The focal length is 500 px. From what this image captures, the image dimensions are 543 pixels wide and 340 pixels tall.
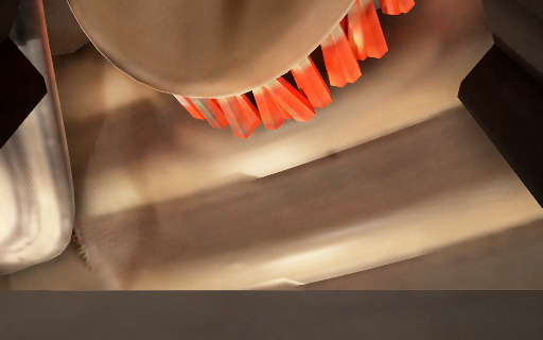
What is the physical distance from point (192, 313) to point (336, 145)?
0.094 metres

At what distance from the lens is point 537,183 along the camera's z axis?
70mm

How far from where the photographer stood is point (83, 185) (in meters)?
0.133

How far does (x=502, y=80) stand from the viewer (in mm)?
86

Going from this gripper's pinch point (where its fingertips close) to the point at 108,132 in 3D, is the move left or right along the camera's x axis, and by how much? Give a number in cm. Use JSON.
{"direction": "left", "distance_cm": 4.0}

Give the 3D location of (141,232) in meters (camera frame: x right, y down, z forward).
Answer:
(-0.034, 0.016, 0.132)

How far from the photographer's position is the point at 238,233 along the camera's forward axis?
118 millimetres

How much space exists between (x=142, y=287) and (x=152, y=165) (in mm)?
32

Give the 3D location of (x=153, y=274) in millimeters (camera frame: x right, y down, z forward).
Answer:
(-30, 26, 127)

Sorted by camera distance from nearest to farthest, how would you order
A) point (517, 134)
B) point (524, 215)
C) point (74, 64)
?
point (517, 134) → point (524, 215) → point (74, 64)

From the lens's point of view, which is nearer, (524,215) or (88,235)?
(524,215)

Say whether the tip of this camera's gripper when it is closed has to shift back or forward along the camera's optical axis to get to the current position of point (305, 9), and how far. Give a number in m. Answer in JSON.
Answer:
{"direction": "back", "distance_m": 0.026}

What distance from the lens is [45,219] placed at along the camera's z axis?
132 mm

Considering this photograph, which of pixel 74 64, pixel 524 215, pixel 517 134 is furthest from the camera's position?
pixel 74 64

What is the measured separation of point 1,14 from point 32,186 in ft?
0.180

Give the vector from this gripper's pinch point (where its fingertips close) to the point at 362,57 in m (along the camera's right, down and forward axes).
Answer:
(0.022, 0.009, 0.000)

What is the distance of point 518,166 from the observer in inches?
2.96

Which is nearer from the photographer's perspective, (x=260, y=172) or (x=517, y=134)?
(x=517, y=134)

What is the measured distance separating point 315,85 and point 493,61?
0.032 m

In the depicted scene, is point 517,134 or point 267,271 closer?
point 517,134

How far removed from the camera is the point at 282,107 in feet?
0.342

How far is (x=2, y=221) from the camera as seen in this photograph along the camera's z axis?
13.3 cm

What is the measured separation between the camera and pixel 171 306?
0.024 meters

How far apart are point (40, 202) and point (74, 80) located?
0.033 meters

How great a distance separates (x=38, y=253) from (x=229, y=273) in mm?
58

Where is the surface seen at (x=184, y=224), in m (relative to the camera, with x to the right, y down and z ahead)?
(-0.022, 0.014, 0.126)

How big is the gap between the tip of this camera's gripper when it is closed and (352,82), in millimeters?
24
